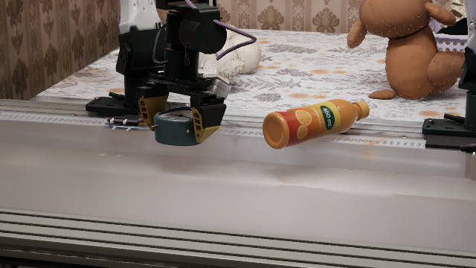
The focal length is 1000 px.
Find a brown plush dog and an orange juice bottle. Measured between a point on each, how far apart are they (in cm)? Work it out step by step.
Brown plush dog: at (425, 68), depth ~ 186.0 cm
Orange juice bottle: at (289, 123), depth ~ 159.8 cm
Gap across the image ~ 28.7 cm
Depth gap = 186.0 - 159.8 = 26.2 cm
Straight-line distance = sqrt(gap across the image**2 + depth gap**2) = sqrt(28.7**2 + 26.2**2) = 38.9 cm
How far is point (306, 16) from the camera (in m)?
2.518
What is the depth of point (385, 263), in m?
1.217
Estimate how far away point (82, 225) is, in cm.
133.9
